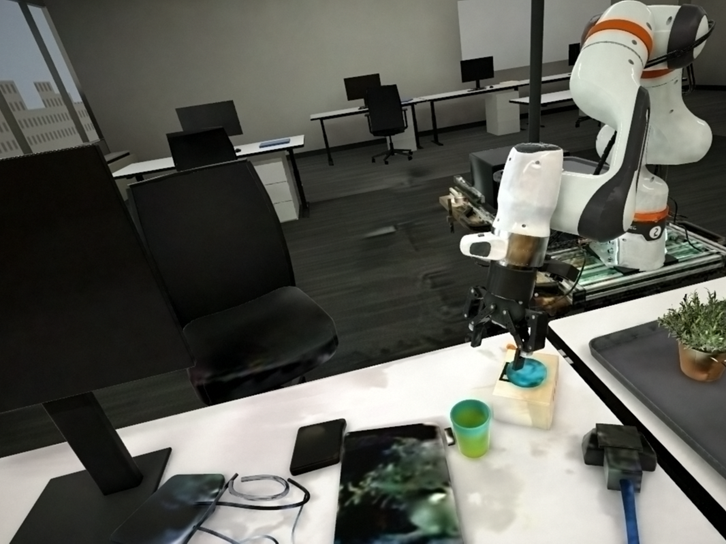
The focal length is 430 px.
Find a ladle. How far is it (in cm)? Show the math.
Pixel: (630, 446)
Edges: (607, 489), (657, 462)
Size in the image = √((657 - 607)² + (489 - 462)²) = 57 px
Actual size ≈ 8.5 cm
Depth = focal length × actual size / size in the image = 430 × 8.5 / 57 = 64.1 cm
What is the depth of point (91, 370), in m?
0.602
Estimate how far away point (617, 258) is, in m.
1.206
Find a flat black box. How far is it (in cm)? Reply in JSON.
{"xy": [319, 445], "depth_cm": 76.3}
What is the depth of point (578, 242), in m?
1.330
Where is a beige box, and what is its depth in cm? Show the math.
Pixel: (529, 403)
Edges: (496, 382), (556, 393)
Size in the image = √((556 - 496)² + (393 - 382)²) = 61 px
Actual size ≈ 11.2 cm
Depth = focal length × actual size / size in the image = 430 × 11.2 / 61 = 79.0 cm
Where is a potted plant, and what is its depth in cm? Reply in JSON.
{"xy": [697, 351], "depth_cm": 75.3}
